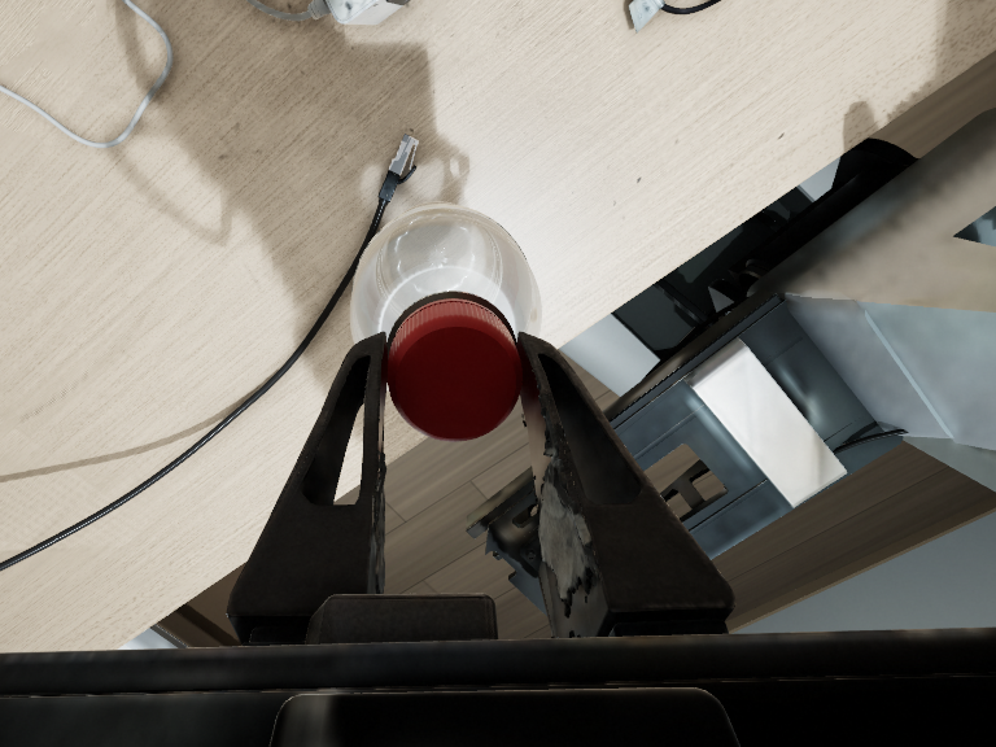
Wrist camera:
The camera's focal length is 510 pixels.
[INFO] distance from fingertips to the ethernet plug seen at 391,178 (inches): 9
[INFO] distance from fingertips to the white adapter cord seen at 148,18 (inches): 11
